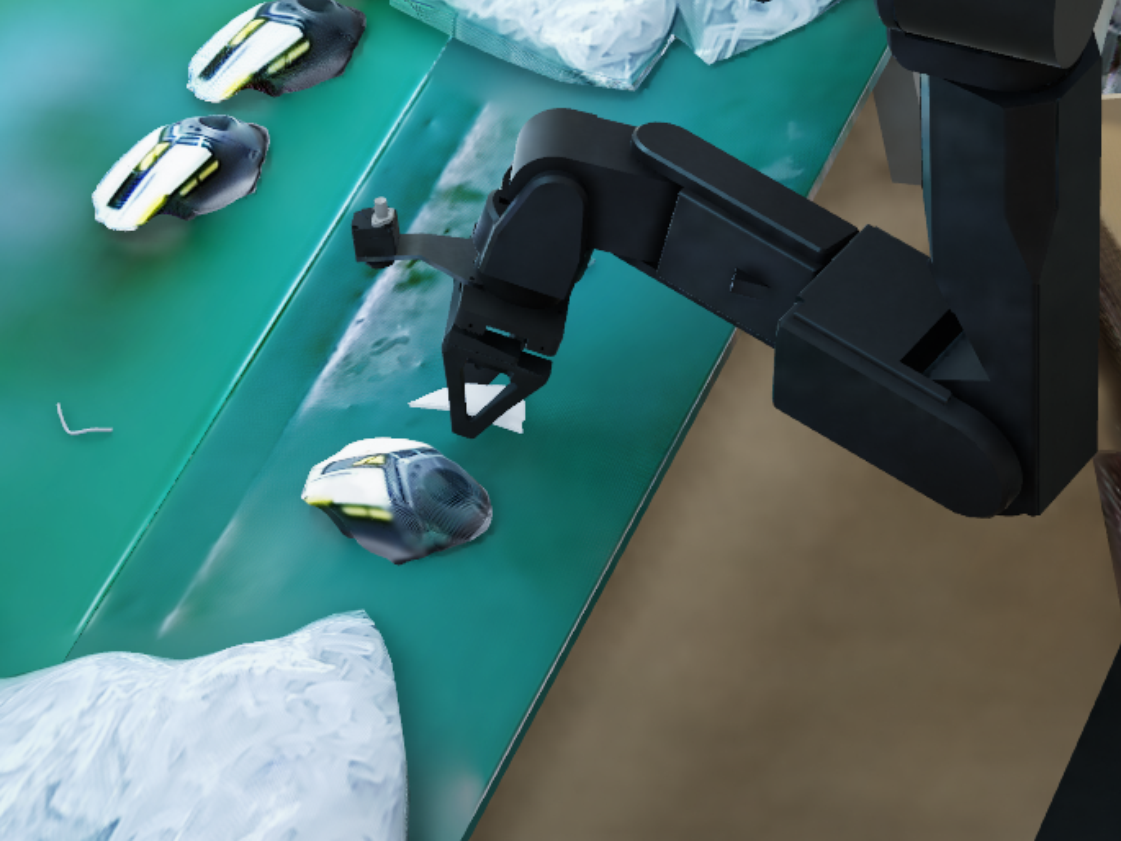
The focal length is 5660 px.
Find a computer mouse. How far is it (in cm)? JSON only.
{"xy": [329, 31], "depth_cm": 379.7}
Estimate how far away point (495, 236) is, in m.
3.365
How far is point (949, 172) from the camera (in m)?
3.124
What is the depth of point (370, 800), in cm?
323.4
